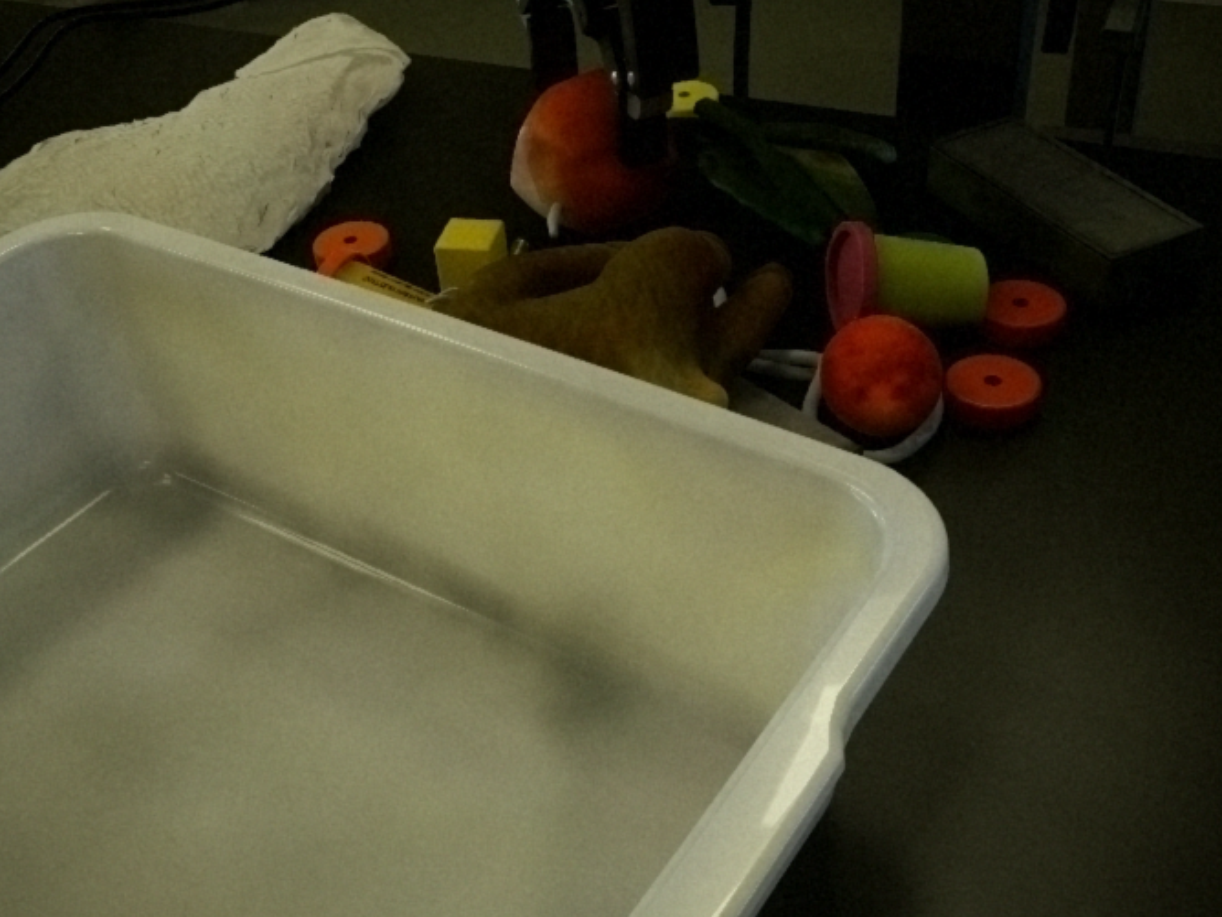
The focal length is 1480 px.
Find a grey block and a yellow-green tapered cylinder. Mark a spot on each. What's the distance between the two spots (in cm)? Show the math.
Grey block: at (1052, 202), depth ≈ 64.0 cm
Yellow-green tapered cylinder: at (935, 273), depth ≈ 59.1 cm
Offset across the image ≈ 7.2 cm
Depth offset = 64.0 - 59.1 = 4.9 cm
Straight-line distance = sqrt(offset across the image^2 + depth offset^2) = sqrt(7.2^2 + 4.9^2) = 8.7 cm
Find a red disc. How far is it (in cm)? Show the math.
Pixel: (979, 394)
Edges: (944, 392), (1040, 392)
Size in pixels = 1040 - 944 = 96 px
Physical size ≈ 3.5 cm
Distance = focal length * physical size / size in pixels = 1480 * 3.5 / 96 = 54.0 cm
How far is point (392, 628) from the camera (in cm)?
50.2
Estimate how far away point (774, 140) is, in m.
0.67
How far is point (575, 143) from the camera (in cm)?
65.0
